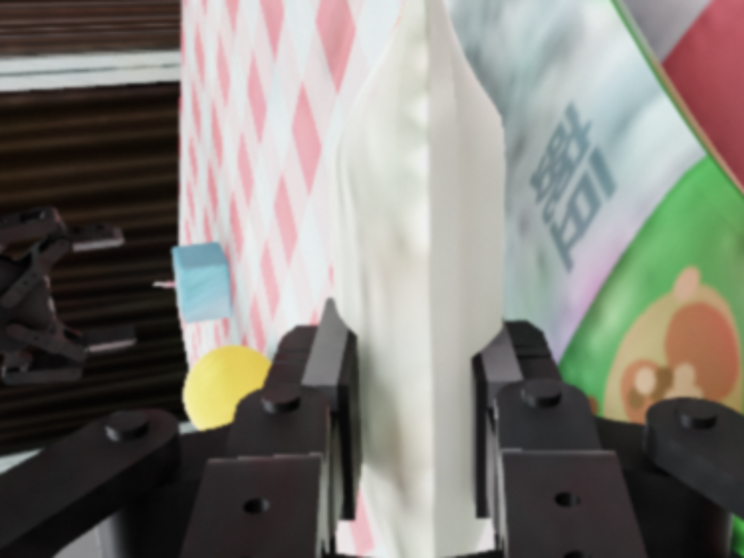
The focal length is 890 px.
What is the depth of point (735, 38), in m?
0.143
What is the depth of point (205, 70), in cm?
70.2
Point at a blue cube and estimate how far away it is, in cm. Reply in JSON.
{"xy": [199, 288], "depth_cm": 71.8}
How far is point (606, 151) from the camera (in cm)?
14.6
